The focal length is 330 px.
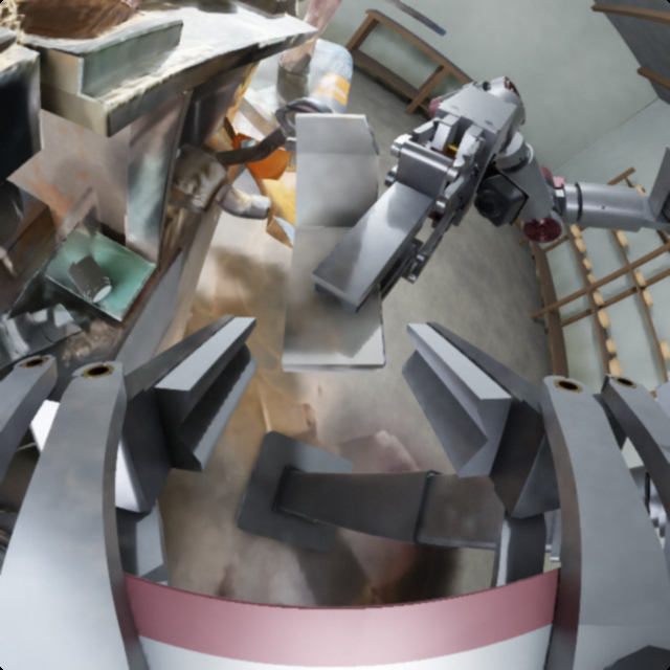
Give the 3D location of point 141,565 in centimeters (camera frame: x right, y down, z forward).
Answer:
(-3.1, 3.7, 3.6)

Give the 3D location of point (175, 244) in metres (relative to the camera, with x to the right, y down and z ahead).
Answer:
(-0.197, -0.112, 0.358)

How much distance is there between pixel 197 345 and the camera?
77 millimetres

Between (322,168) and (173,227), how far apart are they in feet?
0.829

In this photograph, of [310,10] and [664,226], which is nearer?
[664,226]

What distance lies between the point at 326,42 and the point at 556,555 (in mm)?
1152

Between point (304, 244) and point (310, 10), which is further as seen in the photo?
point (310, 10)

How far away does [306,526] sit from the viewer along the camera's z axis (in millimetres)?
1146

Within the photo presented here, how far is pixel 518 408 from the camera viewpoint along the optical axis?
54 millimetres

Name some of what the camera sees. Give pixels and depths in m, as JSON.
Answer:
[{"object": "small grey cylinder", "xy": [85, 278], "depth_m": 0.255}, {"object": "silvery grey roll", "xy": [58, 325], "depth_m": 0.246}]

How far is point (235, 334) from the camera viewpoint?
0.300 feet

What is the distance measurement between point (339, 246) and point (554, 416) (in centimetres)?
10.1

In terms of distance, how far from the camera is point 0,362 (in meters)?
0.199

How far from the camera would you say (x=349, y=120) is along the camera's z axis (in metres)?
0.109

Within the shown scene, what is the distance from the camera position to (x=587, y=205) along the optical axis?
39.8cm

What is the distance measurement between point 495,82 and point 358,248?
1.087 feet

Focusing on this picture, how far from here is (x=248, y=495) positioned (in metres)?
1.088

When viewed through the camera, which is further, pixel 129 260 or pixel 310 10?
pixel 310 10
